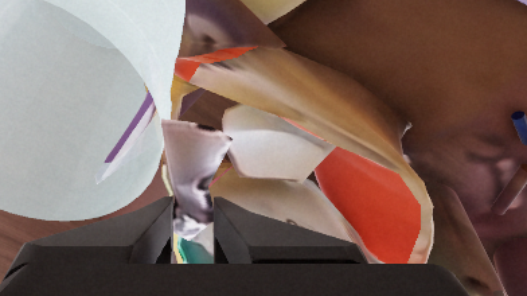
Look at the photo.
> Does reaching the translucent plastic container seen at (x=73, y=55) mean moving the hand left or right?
Hmm, left.
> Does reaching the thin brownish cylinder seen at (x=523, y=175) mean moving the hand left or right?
Hmm, right.
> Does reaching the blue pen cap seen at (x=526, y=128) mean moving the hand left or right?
Hmm, right.
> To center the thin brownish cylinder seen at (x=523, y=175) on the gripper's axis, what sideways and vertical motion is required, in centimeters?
Move 23.2cm to the right and 7.4cm down.
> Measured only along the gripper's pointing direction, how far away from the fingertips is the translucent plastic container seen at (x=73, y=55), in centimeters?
Roughly 19.1cm.
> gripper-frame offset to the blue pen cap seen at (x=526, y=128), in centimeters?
It's 21.8cm to the right, 3.5cm down and 17.7cm forward.
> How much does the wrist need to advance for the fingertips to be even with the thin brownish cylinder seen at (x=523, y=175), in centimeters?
Still 18.6cm.
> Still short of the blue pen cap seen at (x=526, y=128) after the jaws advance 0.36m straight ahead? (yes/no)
No.
